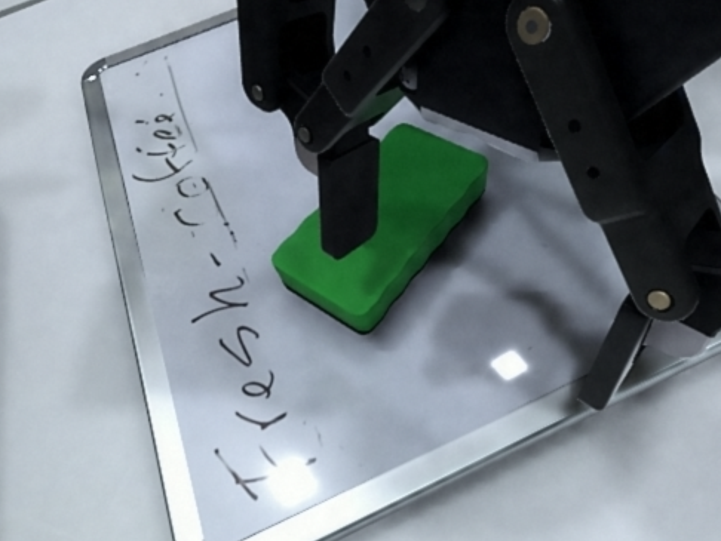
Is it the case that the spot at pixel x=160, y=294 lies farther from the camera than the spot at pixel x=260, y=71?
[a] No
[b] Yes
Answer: b
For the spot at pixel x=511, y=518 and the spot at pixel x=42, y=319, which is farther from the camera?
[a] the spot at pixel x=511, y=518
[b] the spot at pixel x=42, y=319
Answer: b
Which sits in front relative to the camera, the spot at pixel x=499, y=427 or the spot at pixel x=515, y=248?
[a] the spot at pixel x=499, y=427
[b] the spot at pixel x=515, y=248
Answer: a
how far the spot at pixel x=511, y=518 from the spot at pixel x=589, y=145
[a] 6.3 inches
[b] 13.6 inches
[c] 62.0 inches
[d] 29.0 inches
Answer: a
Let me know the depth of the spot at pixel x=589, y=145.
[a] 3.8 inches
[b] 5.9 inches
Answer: a
